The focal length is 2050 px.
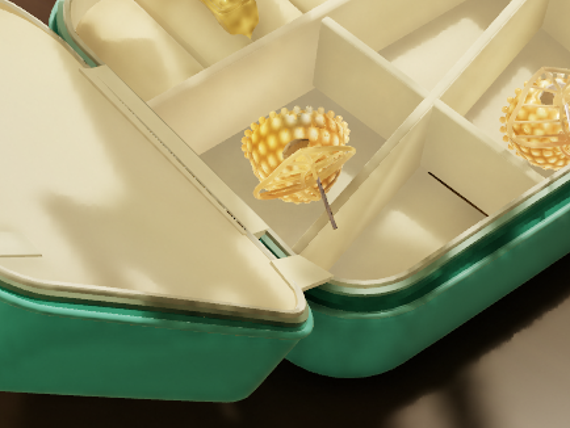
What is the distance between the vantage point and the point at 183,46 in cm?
39.0

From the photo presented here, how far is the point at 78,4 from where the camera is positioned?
0.388 metres

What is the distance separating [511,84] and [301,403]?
86mm

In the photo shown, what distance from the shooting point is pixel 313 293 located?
0.350 m

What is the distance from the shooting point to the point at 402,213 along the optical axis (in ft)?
1.270

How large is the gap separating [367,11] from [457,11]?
0.030m

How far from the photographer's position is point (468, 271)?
0.356m

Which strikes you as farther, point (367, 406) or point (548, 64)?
point (548, 64)

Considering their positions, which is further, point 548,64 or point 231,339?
point 548,64

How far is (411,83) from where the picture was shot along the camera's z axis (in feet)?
1.247

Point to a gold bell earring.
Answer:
(569,110)

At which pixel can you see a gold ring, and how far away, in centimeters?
(242, 16), 39.0 centimeters

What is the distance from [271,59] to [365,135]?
1.03 inches

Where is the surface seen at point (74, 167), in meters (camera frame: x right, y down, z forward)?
(-0.035, -0.008, 0.335)

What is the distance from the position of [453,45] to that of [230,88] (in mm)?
56

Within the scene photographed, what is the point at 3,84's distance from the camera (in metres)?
0.347

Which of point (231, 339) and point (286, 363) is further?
point (286, 363)

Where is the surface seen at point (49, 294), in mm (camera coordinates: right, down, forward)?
(-32, 11, 274)

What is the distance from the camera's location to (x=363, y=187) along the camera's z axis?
0.367 m
